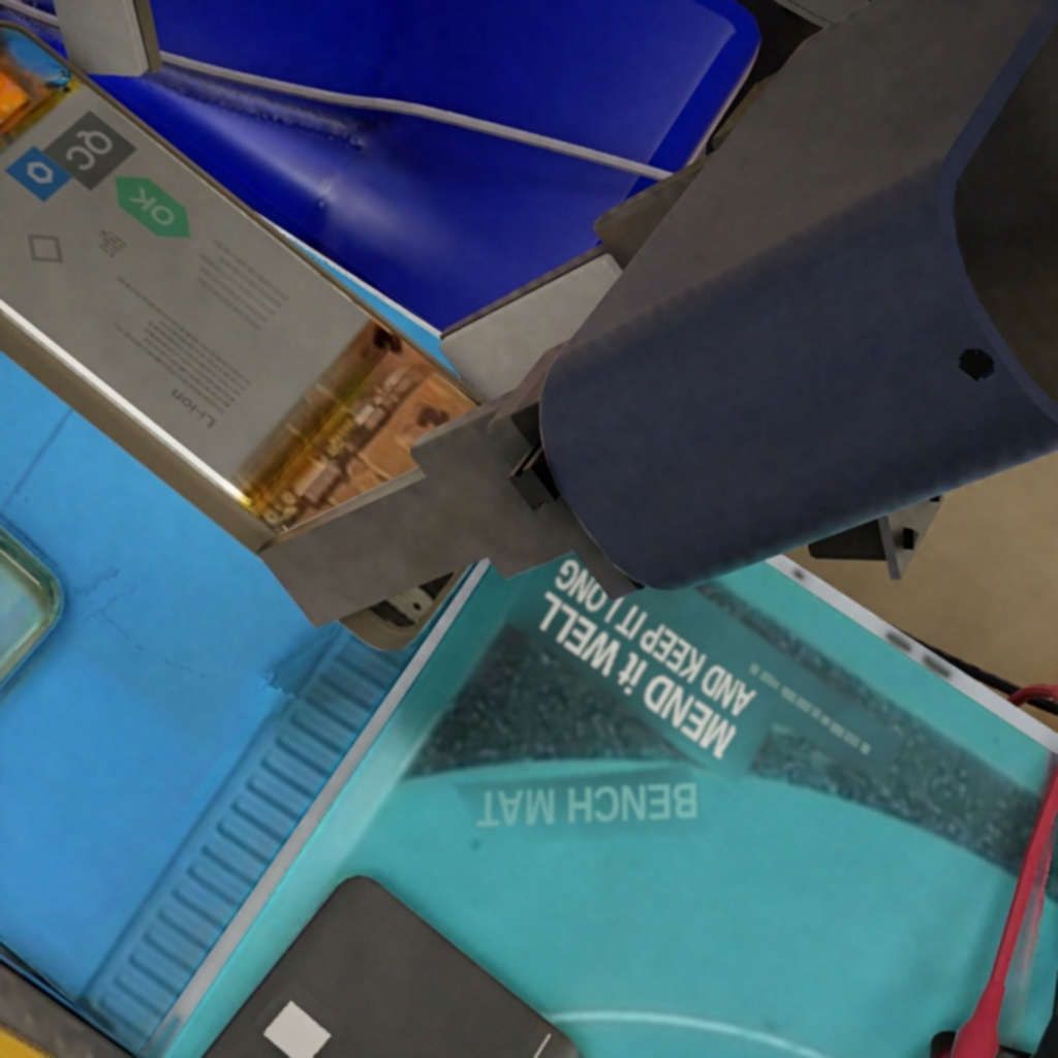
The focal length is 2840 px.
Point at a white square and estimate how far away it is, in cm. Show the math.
Location: (293, 1033)
Edges: (276, 1017), (317, 1051)
Size in the image = sqrt((317 - 276)^2 + (1051 - 1017)^2) = 53 px
Physical size ≈ 1.3 cm
Distance from the camera = focal length * physical size / size in the image = 2840 * 1.3 / 53 = 69.7 cm
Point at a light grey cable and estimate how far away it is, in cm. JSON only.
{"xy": [545, 144], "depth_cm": 98.6}
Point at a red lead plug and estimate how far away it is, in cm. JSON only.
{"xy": [971, 1033], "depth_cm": 69.2}
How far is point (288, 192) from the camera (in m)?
1.01
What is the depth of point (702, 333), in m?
0.43
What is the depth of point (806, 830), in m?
0.73
